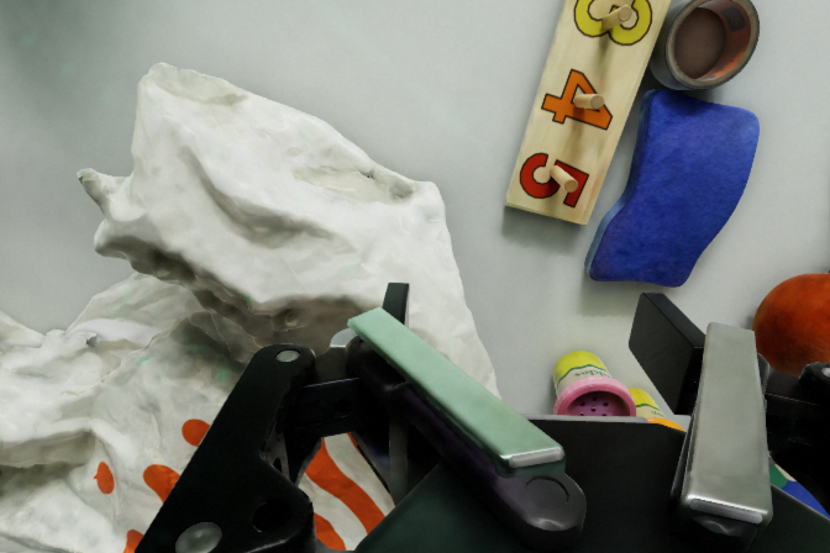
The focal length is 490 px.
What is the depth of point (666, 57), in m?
0.255
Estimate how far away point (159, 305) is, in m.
0.357
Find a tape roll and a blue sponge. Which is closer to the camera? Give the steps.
Tape roll: at (745, 15), depth ~ 24.7 cm
Blue sponge: at (649, 221), depth ~ 29.7 cm
Comparison: 24.7 < 29.7
Closer to the camera: tape roll
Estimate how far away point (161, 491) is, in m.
0.346
